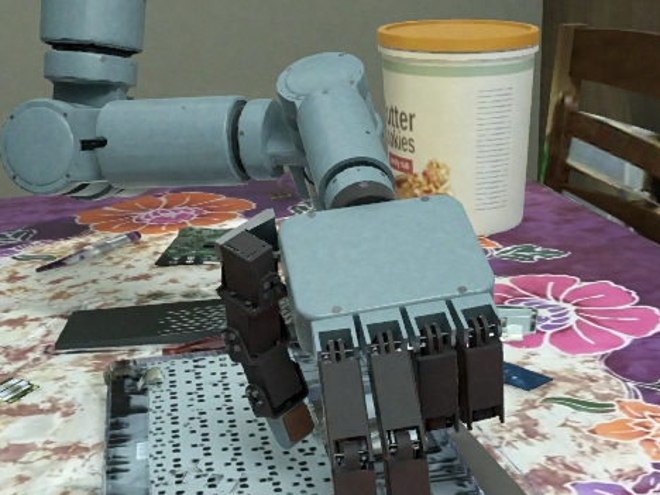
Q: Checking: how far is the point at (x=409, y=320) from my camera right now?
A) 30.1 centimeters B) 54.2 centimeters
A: B) 54.2 centimeters
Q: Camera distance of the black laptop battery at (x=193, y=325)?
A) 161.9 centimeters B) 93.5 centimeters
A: B) 93.5 centimeters
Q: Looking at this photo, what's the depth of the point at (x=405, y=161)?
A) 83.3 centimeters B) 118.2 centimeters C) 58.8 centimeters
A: B) 118.2 centimeters
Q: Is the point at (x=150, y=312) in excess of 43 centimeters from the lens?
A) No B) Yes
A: B) Yes
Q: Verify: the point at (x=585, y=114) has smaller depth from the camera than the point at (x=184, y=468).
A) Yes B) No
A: B) No
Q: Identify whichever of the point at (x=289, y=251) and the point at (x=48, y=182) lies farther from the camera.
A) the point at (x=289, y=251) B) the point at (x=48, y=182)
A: B) the point at (x=48, y=182)
